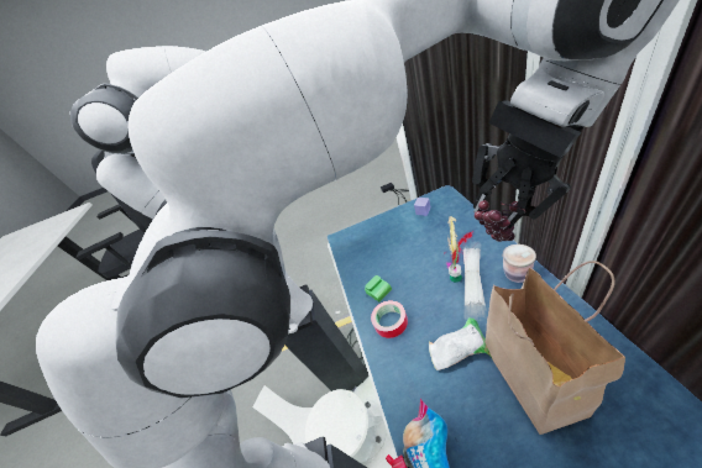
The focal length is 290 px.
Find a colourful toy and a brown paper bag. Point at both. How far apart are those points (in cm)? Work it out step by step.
Colourful toy: pixel (459, 259), depth ≈ 83.9 cm
Brown paper bag: pixel (517, 322), depth ≈ 50.3 cm
Gap in the image plane ≈ 9.2 cm
Depth gap = 83.9 - 50.3 = 33.6 cm
Distance = √(gap in the image plane² + depth gap²) = √(9.2² + 33.6²) = 34.8 cm
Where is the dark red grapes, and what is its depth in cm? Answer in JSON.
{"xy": [487, 217], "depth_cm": 43.7}
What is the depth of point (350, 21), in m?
0.174
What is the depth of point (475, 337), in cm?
71.4
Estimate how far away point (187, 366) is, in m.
0.162
